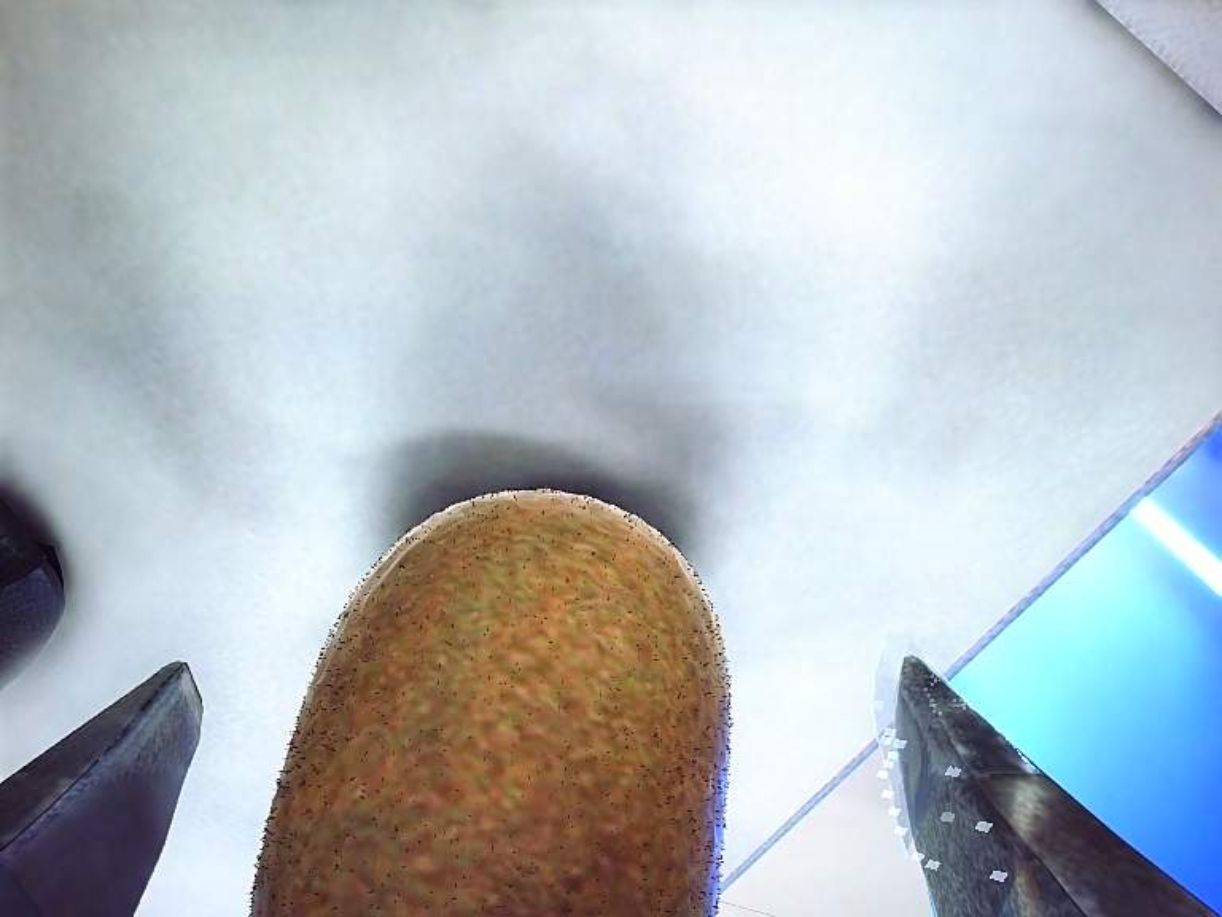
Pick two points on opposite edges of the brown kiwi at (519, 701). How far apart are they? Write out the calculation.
Actual size ≈ 4.5 cm
Edge pixels: (302, 701), (728, 701)
Apparent size = 728 − 302 = 426 px
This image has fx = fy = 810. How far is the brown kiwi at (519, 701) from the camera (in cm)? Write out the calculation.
Depth = focal length × actual size ÷ apparent size = 810 × 4.5 ÷ 426 = 8.6 cm
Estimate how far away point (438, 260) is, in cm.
9.5
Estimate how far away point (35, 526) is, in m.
0.116
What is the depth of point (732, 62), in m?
0.084
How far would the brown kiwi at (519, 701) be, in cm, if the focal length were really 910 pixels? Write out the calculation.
Depth = focal length × actual size ÷ apparent size = 910 × 4.5 ÷ 426 = 9.6 cm
